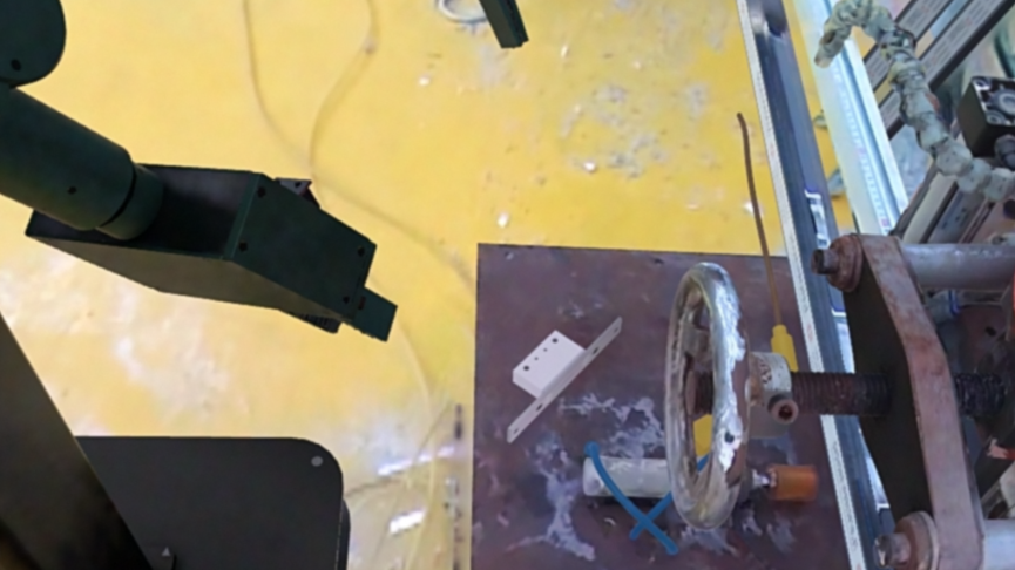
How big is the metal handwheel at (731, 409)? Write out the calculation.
Actual size ≈ 9.3 cm
Opposite edges: (731, 279), (731, 511)
Size in pixels = 511 - 279 = 232 px
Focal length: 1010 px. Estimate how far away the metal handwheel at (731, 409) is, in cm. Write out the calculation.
Distance = focal length · actual size / size in pixels = 1010 · 9.3 / 232 = 40.5 cm
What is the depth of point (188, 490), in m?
1.155
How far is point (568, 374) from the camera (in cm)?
84.5
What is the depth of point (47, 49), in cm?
35.6
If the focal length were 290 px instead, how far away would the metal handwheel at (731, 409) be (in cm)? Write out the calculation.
Distance = focal length · actual size / size in pixels = 290 · 9.3 / 232 = 11.6 cm
